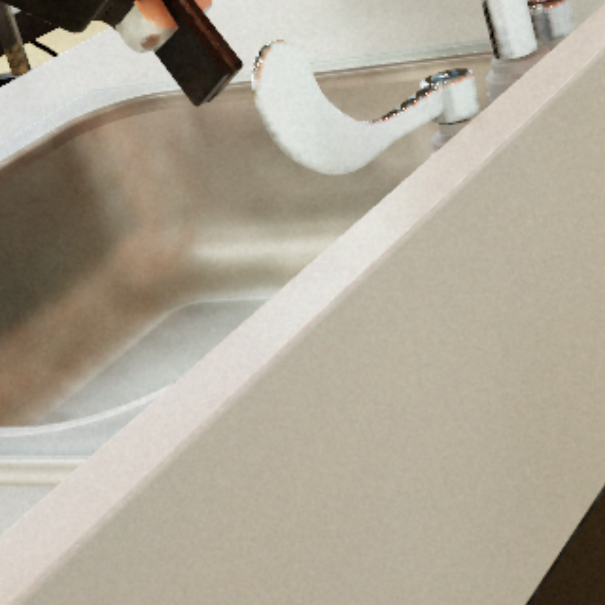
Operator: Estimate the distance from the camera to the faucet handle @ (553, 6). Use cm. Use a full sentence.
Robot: Seen from the camera, the faucet handle @ (553, 6) lies at a depth of 76.2 cm.
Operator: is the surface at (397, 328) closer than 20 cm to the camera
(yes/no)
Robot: no
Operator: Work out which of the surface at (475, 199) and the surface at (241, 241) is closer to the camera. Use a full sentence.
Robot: Comparing how far the surface at (475, 199) and the surface at (241, 241) are from the camera, the nearer is the surface at (475, 199).
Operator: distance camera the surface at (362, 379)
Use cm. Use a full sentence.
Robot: The estimated depth of the surface at (362, 379) from the camera is 40.2 cm.
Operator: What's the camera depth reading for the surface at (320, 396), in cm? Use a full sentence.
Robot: The z-distance from the camera to the surface at (320, 396) is 38.7 cm.
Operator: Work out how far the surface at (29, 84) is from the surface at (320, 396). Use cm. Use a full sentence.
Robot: Measured in 3D, the distance from the surface at (29, 84) to the surface at (320, 396) is 87.7 cm.
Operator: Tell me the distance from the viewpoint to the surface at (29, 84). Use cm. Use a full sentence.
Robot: Measured from the camera, the surface at (29, 84) is 122.8 cm away.
